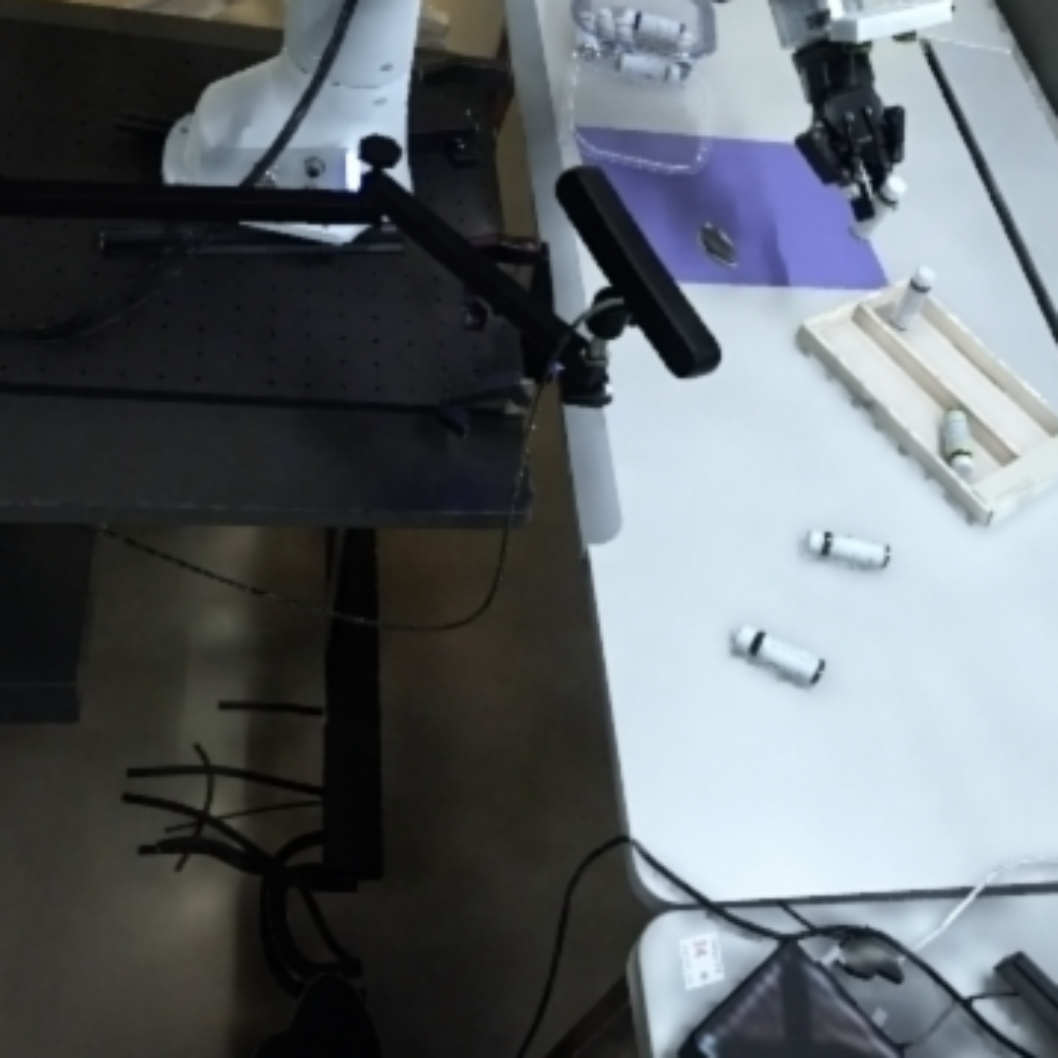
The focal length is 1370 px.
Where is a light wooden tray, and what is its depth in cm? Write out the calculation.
Position in the image: (956, 370)
Edge pixels: (851, 301), (1043, 493)
Size in the image = sqrt((1043 - 851)**2 + (493 - 301)**2) = 272 px
True size ~ 29.5 cm
Distance = focal length * true size / size in the image = 1370 * 29.5 / 272 = 148.6 cm
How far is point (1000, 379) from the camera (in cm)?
150.0
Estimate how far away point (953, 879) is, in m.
1.094
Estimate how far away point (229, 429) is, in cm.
114.4
